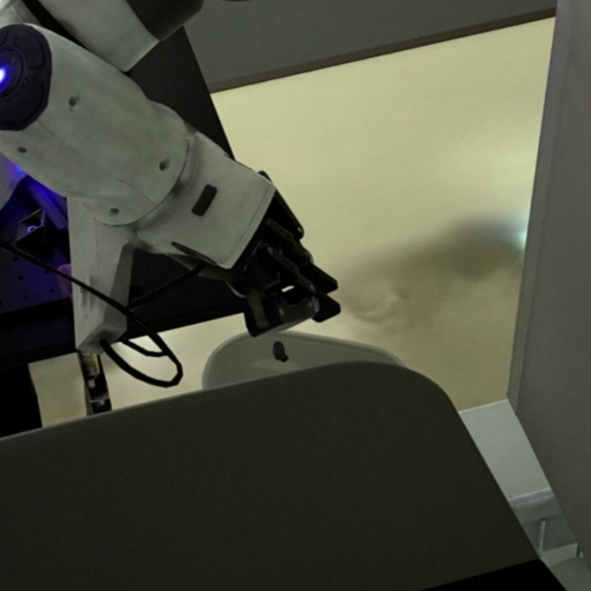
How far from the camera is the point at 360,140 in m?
3.116

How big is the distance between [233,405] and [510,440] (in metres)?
0.884

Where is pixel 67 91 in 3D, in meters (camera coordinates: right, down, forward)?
(-0.138, -0.123, 1.168)

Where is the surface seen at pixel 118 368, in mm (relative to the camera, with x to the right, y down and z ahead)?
(-259, 107, 2827)

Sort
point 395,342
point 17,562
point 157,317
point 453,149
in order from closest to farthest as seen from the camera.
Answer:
point 17,562 → point 157,317 → point 395,342 → point 453,149

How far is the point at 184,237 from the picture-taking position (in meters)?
1.240

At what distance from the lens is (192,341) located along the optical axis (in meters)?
2.858

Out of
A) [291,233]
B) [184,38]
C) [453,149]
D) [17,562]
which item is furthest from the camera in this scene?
[453,149]

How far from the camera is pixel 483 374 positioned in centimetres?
281.6

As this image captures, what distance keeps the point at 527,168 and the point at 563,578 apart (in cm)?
156.7

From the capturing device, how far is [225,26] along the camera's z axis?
10.791 feet

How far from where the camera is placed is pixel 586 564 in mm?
1588

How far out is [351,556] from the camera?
0.812 meters

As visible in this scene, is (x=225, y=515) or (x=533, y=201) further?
(x=533, y=201)

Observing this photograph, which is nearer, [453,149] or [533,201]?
[533,201]

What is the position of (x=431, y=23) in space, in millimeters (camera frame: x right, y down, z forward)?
(233, -465, 3290)

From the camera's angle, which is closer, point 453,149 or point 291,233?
point 291,233

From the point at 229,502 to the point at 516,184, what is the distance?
2271 mm

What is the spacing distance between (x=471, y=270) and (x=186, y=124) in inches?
67.37

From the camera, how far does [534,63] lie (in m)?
3.227

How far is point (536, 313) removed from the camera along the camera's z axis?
1071 mm

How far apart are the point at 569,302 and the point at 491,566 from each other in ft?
0.780

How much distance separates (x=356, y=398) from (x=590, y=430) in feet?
0.686
